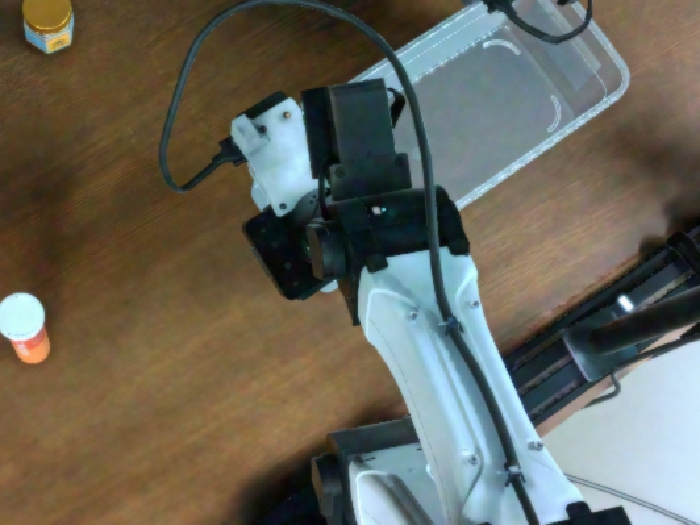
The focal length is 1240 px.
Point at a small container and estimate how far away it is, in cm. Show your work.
Location: (59, 38)
Opposite edges: (26, 37), (72, 34)
Size in the image = √((72 − 26)² + (37 − 34)²) = 46 px
True size ≈ 4.0 cm
Distance = focal length × true size ÷ size in the image = 1240 × 4.0 ÷ 46 = 107.8 cm
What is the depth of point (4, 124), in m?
1.057
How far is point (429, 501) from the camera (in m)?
0.749
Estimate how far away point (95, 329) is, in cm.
101.9
